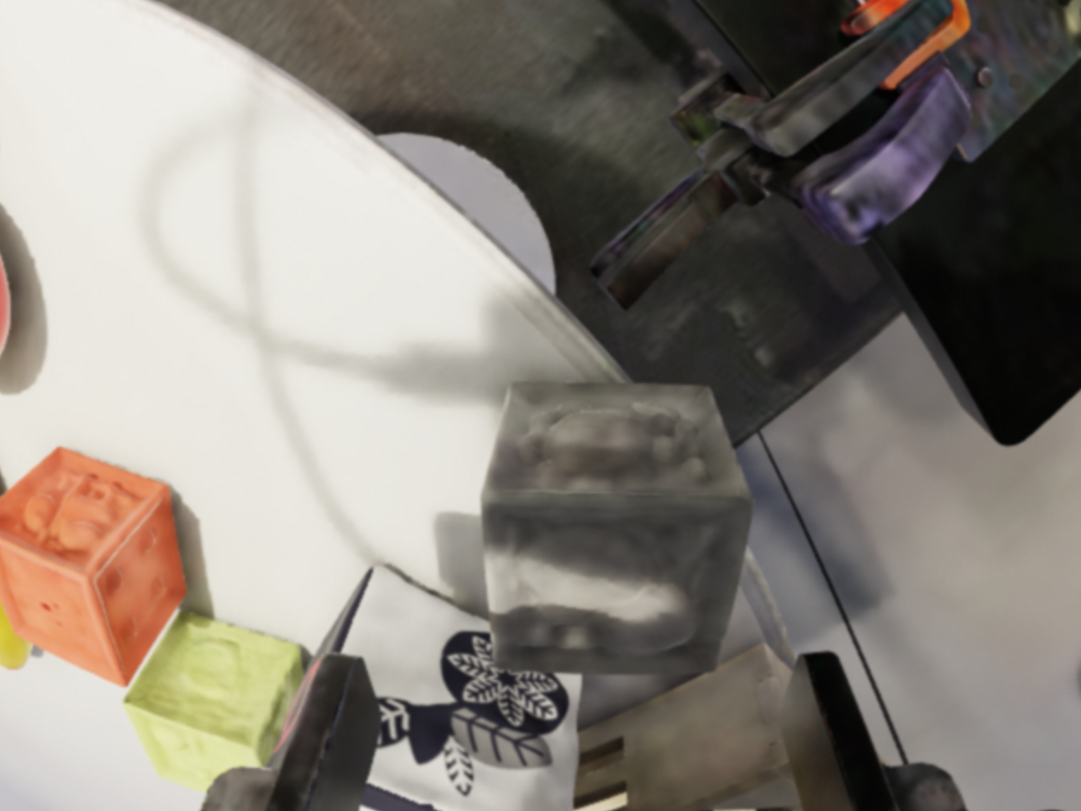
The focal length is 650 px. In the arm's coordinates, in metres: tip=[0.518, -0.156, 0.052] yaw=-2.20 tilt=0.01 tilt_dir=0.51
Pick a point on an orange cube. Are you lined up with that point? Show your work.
Orange cube: at (106, 561)
Spot straight below the gripper: (581, 591)
Offset right in the picture ~ -0.139 m
Offset up in the picture ~ -0.017 m, after correcting for the viewing angle (in raw pixels, the point is above the landing spot)
Picture right, in the arm's axes = (cos(yaw), sin(yaw)) = (cos(-2.20), sin(-2.20)) = (-0.589, -0.808)
Picture up, in the arm's axes = (-sin(yaw), cos(yaw)) = (0.808, -0.589)
Move = offset right * picture right + offset up * picture up = -0.139 * (-0.589, -0.808) + (-0.017) * (0.808, -0.589) = (0.068, 0.122) m
New position = tip + move = (0.518, -0.156) + (0.068, 0.122) = (0.586, -0.034) m
Distance to move = sqrt(0.068**2 + 0.122**2) = 0.140 m
Lined up (within 0.02 m)? 0.140 >= 0.02, so no
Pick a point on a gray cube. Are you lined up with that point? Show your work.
Gray cube: at (657, 546)
Spot straight below the gripper: (581, 591)
Offset right in the picture ~ 0.015 m
Offset up in the picture ~ 0.011 m
Picture right, in the arm's axes = (cos(yaw), sin(yaw)) = (cos(-2.20), sin(-2.20)) = (-0.589, -0.808)
Picture up, in the arm's axes = (-sin(yaw), cos(yaw)) = (0.808, -0.589)
Move = offset right * picture right + offset up * picture up = 0.015 * (-0.589, -0.808) + 0.011 * (0.808, -0.589) = (0.000, -0.019) m
New position = tip + move = (0.518, -0.156) + (0.000, -0.019) = (0.518, -0.175) m
Distance to move = sqrt(0.000**2 + (-0.019)**2) = 0.019 m
Lined up (within 0.02 m)? 0.019 < 0.02, so yes
